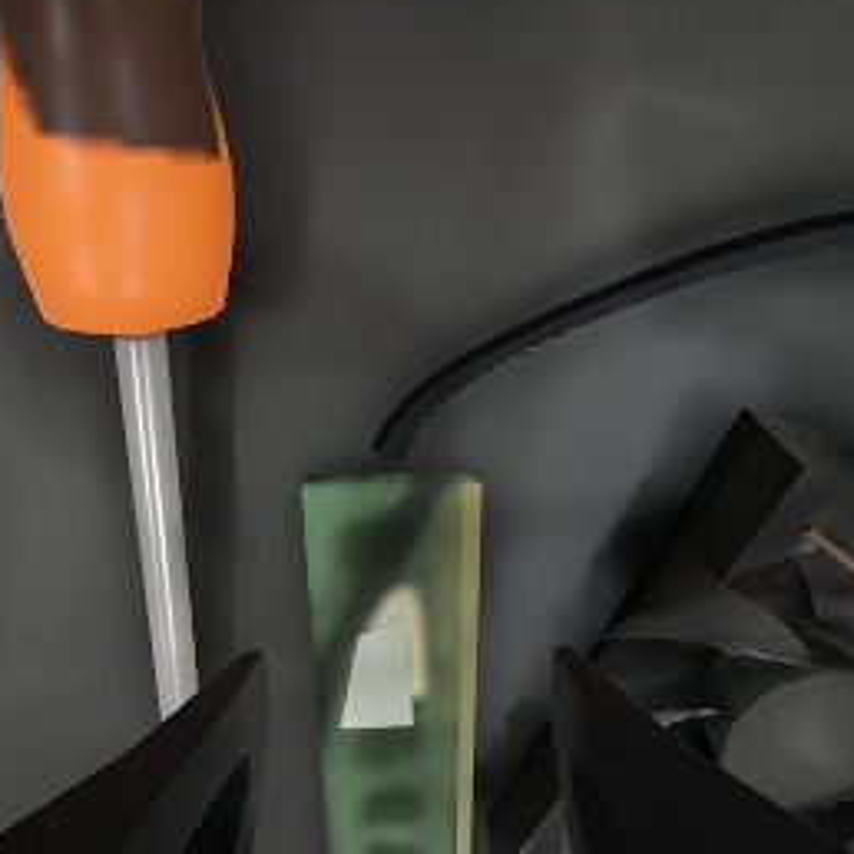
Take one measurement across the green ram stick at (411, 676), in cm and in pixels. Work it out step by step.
Actual size ~ 3.0 cm
Opposite edges: (315, 676), (476, 676)
Size in pixels = 476 - 315 = 161 px
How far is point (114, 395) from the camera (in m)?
0.117
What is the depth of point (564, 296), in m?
0.112
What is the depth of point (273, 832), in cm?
15.4
